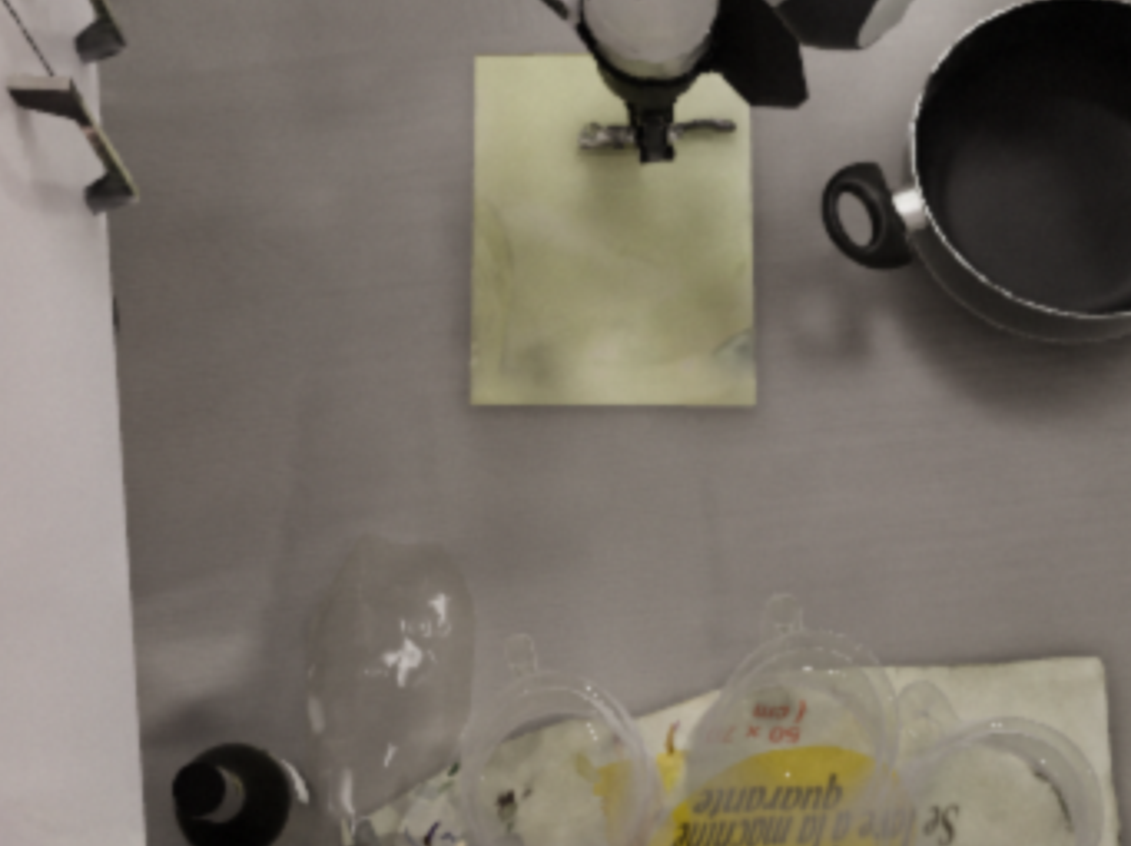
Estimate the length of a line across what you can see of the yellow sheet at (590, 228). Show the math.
True size ≈ 21.0 cm
Endpoints: (475, 228), (752, 228)
Size in the image = 752 - 475 = 277 px
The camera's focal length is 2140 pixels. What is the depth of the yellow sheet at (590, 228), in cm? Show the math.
Distance = focal length × true size / size in the image = 2140 × 21.0 / 277 = 162.2 cm
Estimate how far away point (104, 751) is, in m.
0.972
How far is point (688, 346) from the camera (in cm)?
159.1
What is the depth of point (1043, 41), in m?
1.610
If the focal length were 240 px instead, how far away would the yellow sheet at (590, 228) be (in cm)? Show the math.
Distance = focal length × true size / size in the image = 240 × 21.0 / 277 = 18.2 cm
